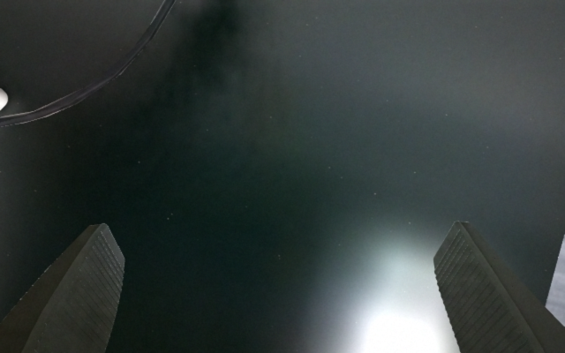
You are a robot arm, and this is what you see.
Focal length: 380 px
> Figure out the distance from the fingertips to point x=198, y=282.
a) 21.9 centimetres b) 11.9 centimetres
a
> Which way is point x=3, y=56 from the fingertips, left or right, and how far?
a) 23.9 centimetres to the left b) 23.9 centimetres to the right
a
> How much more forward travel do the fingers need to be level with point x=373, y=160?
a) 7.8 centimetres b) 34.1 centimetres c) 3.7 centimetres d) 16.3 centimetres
d
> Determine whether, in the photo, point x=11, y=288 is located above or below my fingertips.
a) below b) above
a
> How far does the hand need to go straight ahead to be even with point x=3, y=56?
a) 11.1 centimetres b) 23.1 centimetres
b
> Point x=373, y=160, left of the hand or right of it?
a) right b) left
a
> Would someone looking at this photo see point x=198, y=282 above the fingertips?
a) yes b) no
b
